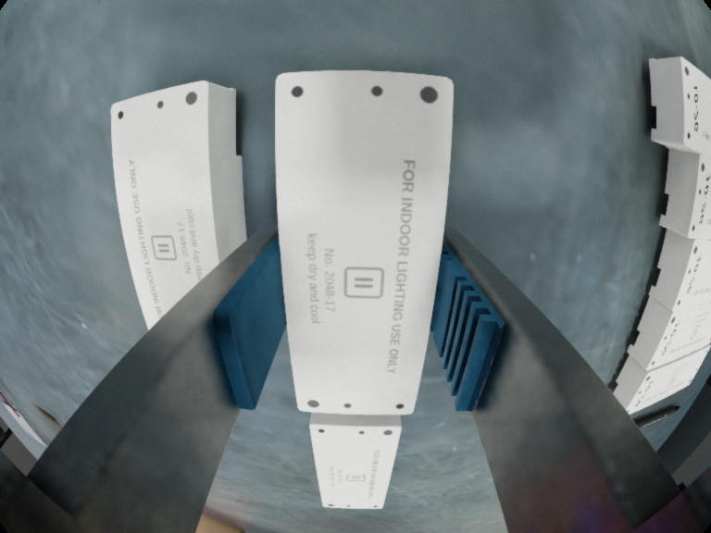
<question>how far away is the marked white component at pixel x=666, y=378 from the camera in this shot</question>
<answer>Around 10.7 centimetres.</answer>
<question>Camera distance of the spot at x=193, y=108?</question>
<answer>Around 6.4 centimetres.</answer>
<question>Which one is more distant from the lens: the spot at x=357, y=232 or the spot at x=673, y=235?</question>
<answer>The spot at x=673, y=235.</answer>
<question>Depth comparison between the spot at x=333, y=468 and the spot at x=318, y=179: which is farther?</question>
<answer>The spot at x=333, y=468.</answer>
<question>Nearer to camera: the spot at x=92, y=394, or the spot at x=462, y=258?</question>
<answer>The spot at x=92, y=394.</answer>
